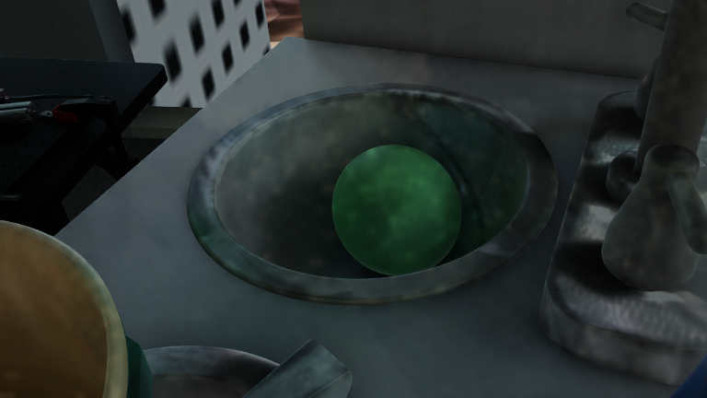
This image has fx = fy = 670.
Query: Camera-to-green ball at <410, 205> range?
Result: roughly 11.9 in
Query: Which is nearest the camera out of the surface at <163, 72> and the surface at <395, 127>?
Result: the surface at <395, 127>
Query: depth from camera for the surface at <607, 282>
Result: roughly 8.7 in
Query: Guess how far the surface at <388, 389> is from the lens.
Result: roughly 8.4 in
